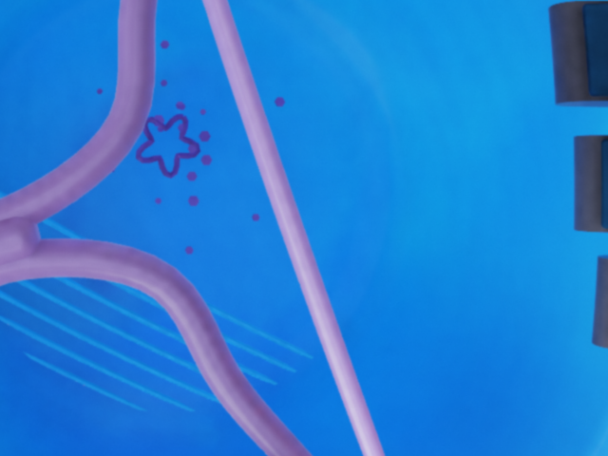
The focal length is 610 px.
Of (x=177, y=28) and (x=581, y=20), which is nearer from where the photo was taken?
(x=581, y=20)

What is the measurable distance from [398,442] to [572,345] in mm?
93

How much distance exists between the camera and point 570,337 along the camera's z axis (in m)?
0.238

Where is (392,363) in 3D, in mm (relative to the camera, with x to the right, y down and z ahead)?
(46, 70, 307)

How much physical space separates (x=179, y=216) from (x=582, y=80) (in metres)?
0.217

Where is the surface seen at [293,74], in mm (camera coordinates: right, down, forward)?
(-6, -80, 315)

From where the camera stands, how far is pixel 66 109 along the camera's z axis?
0.280 m

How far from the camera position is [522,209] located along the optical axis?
0.271 meters

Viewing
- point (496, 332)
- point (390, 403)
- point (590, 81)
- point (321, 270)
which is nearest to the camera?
point (590, 81)

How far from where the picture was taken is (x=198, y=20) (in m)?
0.297

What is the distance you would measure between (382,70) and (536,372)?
0.172 m

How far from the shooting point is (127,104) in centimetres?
8.0

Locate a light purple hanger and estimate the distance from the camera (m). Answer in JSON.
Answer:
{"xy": [2, 247], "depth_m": 0.075}

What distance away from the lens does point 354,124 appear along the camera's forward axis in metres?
0.327

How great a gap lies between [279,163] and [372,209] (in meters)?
0.184

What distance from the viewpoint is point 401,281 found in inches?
12.91

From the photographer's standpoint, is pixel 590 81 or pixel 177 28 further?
pixel 177 28

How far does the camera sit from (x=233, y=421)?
311 millimetres
